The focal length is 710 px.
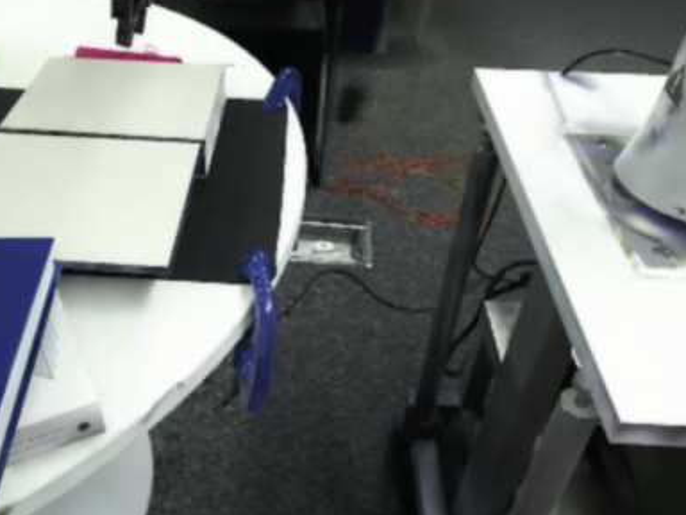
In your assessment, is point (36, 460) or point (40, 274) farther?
point (40, 274)

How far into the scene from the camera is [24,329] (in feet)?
1.618

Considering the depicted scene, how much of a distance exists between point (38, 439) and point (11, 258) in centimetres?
15.1

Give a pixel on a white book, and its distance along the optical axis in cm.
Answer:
[65, 406], 49.3 cm

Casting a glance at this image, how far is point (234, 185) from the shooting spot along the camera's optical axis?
31.09 inches

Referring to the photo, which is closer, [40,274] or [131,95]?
[40,274]

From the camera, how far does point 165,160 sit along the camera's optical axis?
72.7 cm

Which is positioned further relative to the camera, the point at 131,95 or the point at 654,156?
the point at 131,95

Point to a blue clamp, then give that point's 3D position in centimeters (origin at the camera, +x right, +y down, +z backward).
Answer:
(249,388), at (-9.3, 12.9, -69.4)

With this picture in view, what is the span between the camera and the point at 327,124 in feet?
6.537

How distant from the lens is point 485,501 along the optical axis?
108.7cm

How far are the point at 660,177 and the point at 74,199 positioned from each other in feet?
1.861

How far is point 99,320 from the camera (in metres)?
0.612

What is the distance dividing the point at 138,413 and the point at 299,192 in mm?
337

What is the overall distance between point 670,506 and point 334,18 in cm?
133.1

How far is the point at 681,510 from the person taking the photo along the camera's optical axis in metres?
0.902

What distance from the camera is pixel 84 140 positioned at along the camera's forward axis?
2.435 ft

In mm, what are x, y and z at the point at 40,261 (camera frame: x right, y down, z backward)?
(-243, 4, -549)

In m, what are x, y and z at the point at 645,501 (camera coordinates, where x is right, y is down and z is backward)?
(0.392, 0.320, -0.984)
